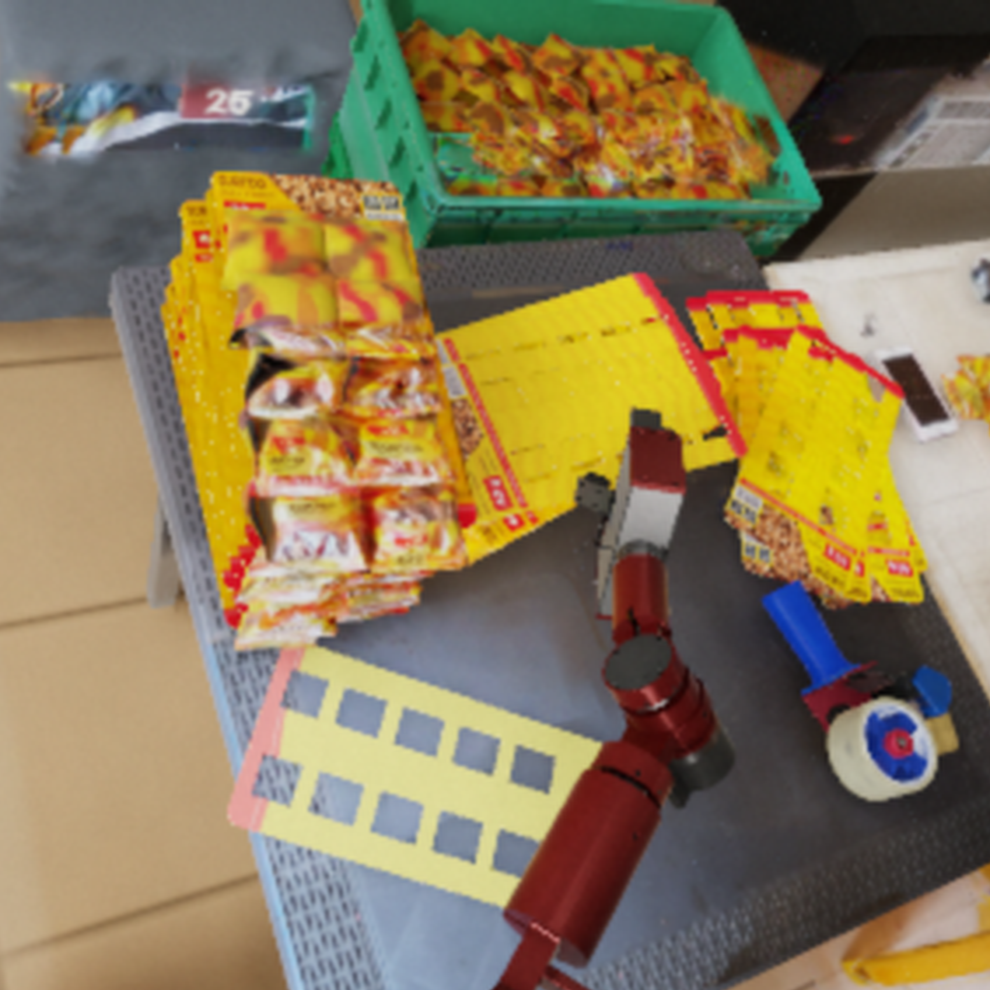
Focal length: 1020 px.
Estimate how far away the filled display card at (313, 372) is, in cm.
78.5
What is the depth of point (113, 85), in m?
1.427
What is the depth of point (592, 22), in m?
1.519
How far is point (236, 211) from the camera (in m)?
0.806
